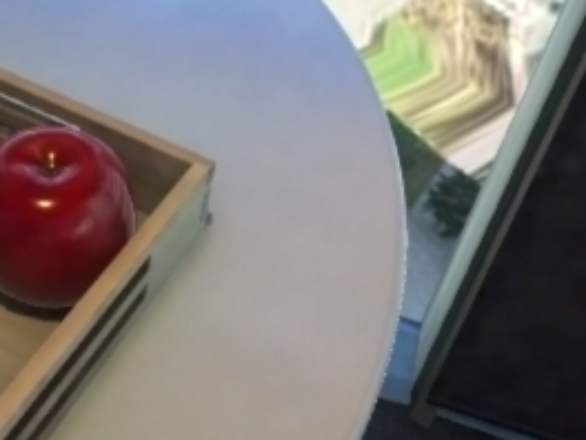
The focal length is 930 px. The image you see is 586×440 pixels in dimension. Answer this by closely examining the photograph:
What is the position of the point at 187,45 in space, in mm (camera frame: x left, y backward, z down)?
(71, -616, -117)

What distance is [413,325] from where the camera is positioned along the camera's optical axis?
1894 mm

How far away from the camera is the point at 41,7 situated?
0.615 meters

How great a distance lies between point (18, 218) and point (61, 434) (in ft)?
0.308

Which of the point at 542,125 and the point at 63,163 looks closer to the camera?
the point at 63,163

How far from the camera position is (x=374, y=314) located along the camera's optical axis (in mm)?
480

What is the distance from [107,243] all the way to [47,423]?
0.259 ft

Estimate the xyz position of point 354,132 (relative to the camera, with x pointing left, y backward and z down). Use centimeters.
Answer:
(-3.8, -58.3, -5.5)

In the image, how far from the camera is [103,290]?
1.274ft

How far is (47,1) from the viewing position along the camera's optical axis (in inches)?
24.47

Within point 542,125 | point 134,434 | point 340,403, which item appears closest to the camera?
point 134,434

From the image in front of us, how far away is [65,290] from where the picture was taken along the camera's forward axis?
407 mm

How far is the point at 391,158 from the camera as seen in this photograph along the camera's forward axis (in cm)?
57.2

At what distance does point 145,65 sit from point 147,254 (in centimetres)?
21.2

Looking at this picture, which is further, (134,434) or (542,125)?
(542,125)

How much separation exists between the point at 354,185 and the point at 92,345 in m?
0.209

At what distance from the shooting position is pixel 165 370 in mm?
430

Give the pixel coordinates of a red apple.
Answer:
(25, 236)
